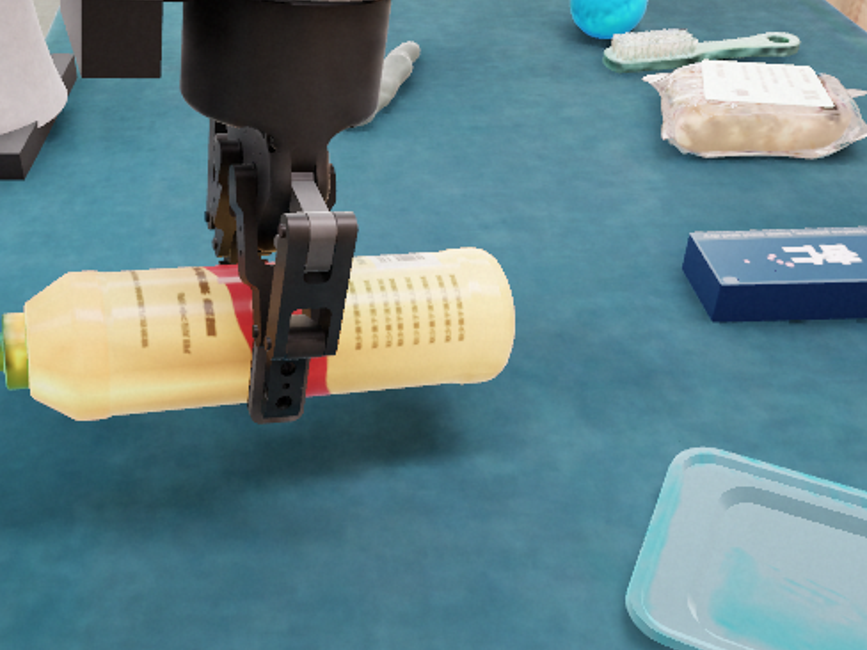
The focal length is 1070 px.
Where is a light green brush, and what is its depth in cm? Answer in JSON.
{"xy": [784, 45], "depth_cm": 85.9}
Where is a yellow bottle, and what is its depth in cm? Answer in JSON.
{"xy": [196, 345], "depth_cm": 41.4}
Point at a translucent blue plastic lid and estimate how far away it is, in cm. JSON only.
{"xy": [757, 569], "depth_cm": 43.2}
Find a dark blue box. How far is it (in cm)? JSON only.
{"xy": [782, 274], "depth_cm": 56.3}
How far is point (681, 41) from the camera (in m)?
0.84
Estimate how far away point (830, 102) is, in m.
0.71
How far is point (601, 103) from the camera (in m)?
0.80
